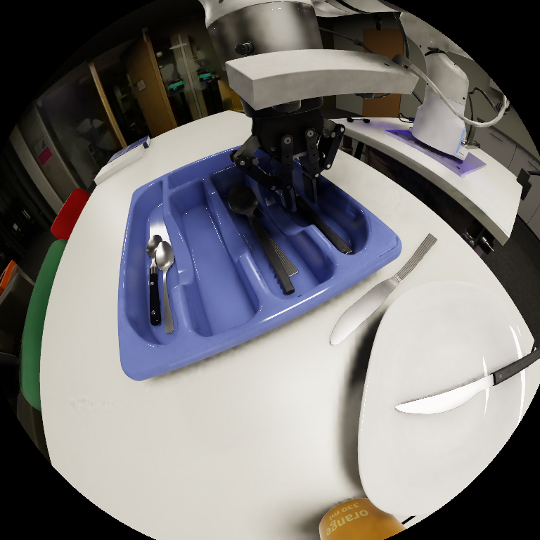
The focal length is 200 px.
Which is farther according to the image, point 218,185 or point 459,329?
point 218,185

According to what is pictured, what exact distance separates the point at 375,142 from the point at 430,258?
14.59 inches

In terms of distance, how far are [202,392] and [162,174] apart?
0.518 metres

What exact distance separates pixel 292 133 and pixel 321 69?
11.0 centimetres

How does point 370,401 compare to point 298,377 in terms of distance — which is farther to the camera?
point 298,377

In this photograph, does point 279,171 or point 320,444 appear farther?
point 279,171

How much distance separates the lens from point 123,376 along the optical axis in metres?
0.160

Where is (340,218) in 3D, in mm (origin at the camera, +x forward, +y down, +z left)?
(230, -63, -86)

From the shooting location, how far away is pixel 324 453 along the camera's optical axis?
0.360 ft

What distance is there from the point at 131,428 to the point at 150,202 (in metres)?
0.352

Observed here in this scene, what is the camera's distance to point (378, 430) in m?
0.091

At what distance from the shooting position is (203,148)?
505mm

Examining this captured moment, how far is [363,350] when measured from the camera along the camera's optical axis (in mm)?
156

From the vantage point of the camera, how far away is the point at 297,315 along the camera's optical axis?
0.143 metres

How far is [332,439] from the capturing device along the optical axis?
0.381ft

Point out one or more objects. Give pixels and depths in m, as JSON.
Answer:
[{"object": "white book", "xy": [114, 166], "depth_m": 0.568}, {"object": "small spoon", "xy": [166, 250], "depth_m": 0.247}, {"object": "black-handled teaspoon", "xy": [153, 312], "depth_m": 0.191}, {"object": "ribbed knife", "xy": [372, 302], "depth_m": 0.177}]

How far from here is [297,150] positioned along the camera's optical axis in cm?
17.9

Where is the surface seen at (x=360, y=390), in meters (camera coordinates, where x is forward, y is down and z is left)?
(0.137, 0.101, -0.076)
